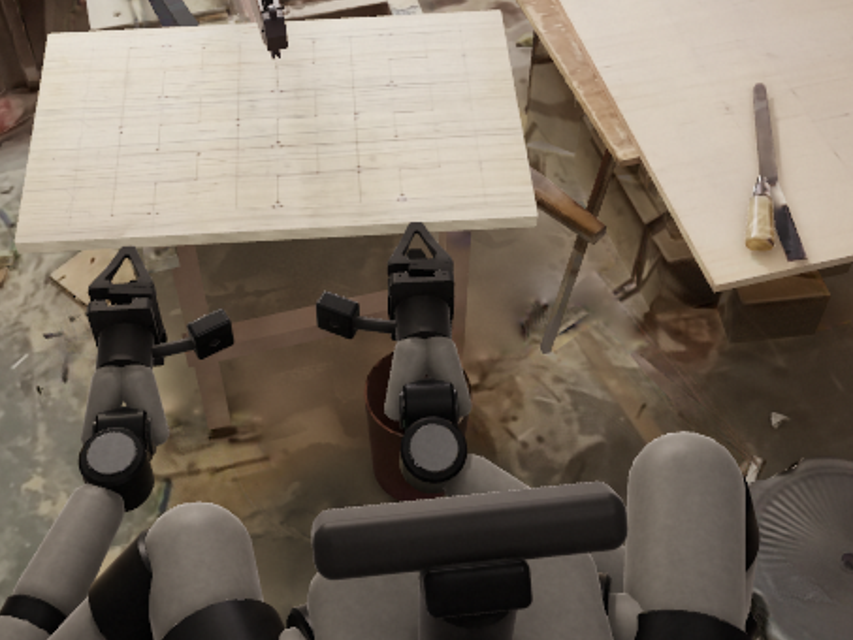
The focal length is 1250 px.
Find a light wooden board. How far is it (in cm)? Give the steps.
Location: (458, 142)
Edge pixels: (30, 143), (519, 118)
Apparent span = √((519 − 30)² + (143 − 118)²) = 490 px
Real span ≈ 57.0 cm
Distance = focal length × real span / apparent span = 1250 × 57.0 / 490 = 145.4 cm
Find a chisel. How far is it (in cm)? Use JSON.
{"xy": [774, 215], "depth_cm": 150.2}
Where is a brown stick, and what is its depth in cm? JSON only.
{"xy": [550, 206], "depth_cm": 162.4}
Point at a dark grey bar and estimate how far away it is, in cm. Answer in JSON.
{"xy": [172, 10], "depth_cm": 178.7}
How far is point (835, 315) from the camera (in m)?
2.316
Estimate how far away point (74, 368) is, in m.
2.280
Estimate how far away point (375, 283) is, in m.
2.391
